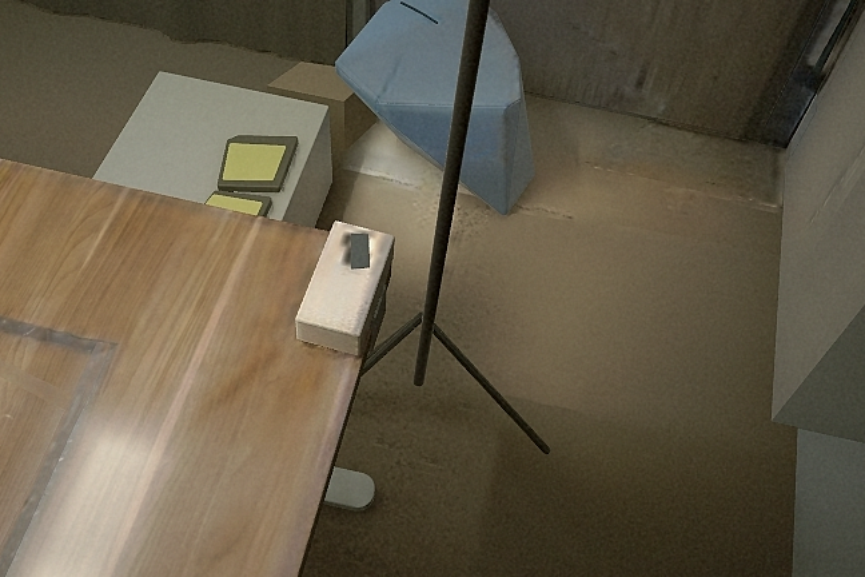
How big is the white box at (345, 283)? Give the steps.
Actual span: about 14.4 cm
Edges: (324, 347), (365, 228)
Span in pixels = sqrt((365 - 324)^2 + (347 - 228)^2) = 126 px
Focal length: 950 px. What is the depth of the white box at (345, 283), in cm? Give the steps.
Distance = focal length * actual span / span in pixels = 950 * 14.4 / 126 = 108.6 cm
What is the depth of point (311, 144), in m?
2.03
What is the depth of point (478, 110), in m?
1.90
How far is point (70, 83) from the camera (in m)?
2.47
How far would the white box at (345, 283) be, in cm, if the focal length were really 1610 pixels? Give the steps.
Distance = focal length * actual span / span in pixels = 1610 * 14.4 / 126 = 184.0 cm
